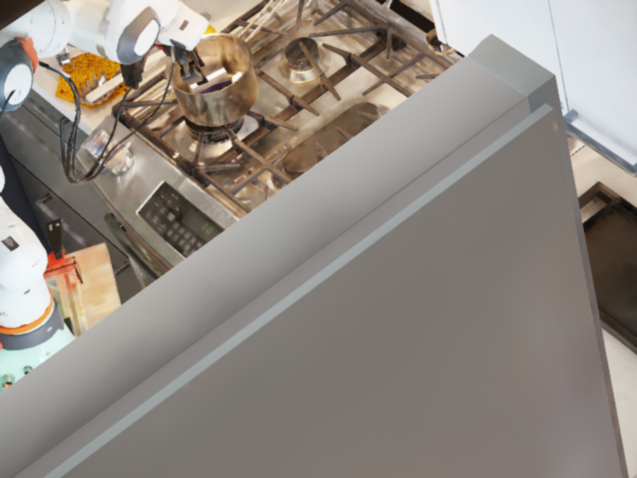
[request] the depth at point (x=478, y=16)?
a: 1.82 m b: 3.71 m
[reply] b
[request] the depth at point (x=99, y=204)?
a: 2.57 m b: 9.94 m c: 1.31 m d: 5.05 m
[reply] d
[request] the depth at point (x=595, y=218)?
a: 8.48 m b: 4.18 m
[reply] b
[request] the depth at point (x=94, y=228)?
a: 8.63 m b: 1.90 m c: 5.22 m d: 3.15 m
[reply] c
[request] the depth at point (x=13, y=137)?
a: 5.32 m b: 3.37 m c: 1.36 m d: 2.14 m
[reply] a
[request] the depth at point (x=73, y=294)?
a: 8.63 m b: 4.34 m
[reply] b
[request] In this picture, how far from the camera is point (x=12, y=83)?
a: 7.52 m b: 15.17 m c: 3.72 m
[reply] c
